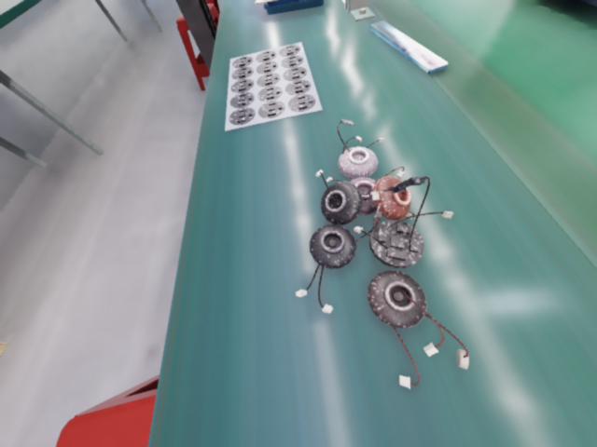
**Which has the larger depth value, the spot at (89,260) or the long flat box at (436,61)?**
spot at (89,260)

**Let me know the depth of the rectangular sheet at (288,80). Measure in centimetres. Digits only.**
33

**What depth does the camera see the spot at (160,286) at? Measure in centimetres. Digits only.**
100

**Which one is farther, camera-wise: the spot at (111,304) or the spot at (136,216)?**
spot at (136,216)

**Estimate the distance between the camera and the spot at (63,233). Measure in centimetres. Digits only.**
127

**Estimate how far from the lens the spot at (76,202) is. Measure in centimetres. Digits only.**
138

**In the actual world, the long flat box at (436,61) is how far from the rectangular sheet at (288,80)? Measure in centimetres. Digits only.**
22

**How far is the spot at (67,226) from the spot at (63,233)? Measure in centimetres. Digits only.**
5

